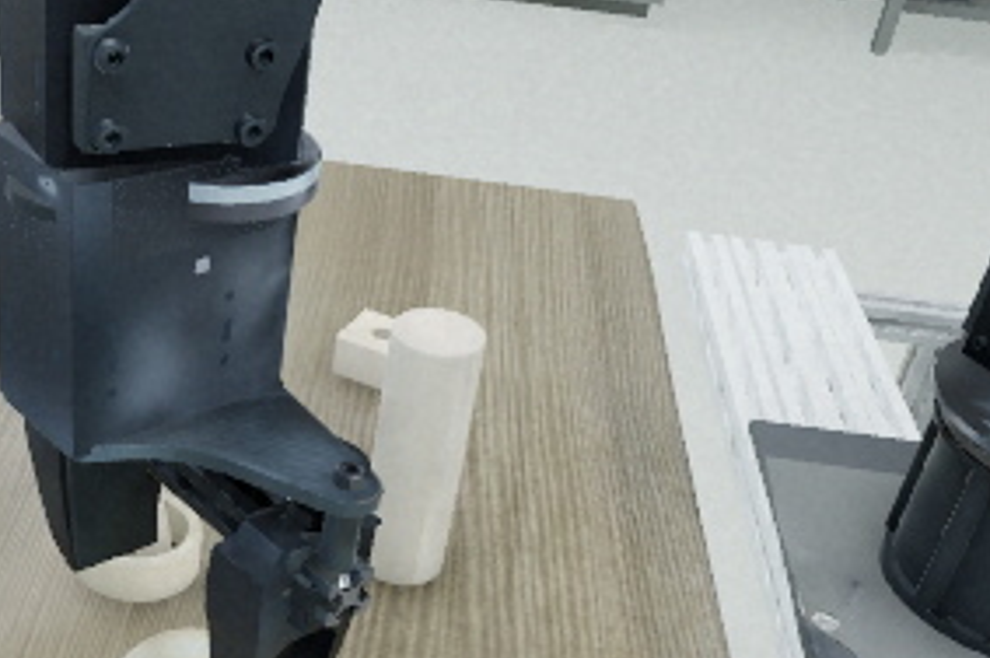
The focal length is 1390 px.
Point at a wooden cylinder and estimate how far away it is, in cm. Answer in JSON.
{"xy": [435, 393], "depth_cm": 42.1}
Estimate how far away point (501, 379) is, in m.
0.584
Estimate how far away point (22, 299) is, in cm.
23.7
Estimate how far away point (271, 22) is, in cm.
21.0
